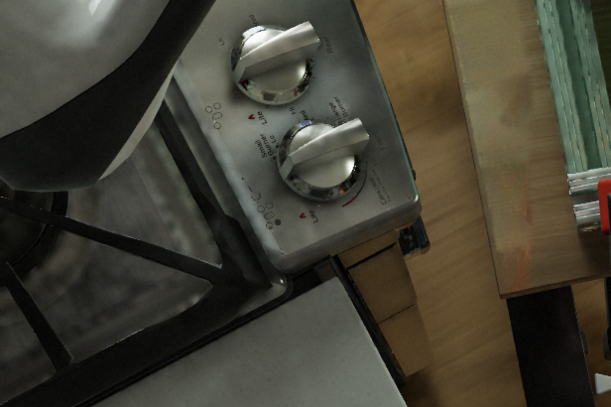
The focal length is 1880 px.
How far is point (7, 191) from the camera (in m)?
1.20
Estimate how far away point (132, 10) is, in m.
0.78
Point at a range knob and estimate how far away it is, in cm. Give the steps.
Position in the image: (309, 173)
Edges: (276, 161), (361, 159)
Apparent size = √((361 − 276)² + (161 − 159)²) = 85 px
True size ≈ 5.3 cm
Depth = focal length × true size ÷ apparent size = 1880 × 5.3 ÷ 85 = 117.2 cm
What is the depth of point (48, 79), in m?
0.80
